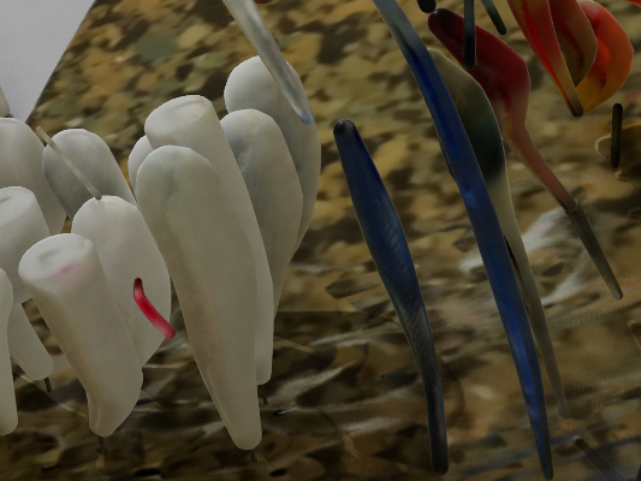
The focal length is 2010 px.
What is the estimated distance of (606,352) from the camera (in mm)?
486

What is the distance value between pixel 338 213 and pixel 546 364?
11.2 cm

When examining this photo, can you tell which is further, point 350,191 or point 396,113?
point 396,113

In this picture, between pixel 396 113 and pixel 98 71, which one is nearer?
pixel 396 113

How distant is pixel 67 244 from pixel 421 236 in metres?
0.118

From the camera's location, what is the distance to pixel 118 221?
47.2cm

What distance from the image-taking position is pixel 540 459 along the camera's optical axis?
448mm

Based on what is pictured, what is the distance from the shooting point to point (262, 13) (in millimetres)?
643

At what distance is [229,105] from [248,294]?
0.231 feet

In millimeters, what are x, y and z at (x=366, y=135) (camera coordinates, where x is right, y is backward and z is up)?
(13, -578, 30)

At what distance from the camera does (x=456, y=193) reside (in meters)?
0.546

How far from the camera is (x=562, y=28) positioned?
50.8cm

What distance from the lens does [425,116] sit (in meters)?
0.577

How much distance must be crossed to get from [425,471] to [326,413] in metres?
0.035

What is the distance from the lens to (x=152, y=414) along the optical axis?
1.680 ft

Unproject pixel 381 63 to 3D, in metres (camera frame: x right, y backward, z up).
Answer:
(0.018, -0.604, 0.053)
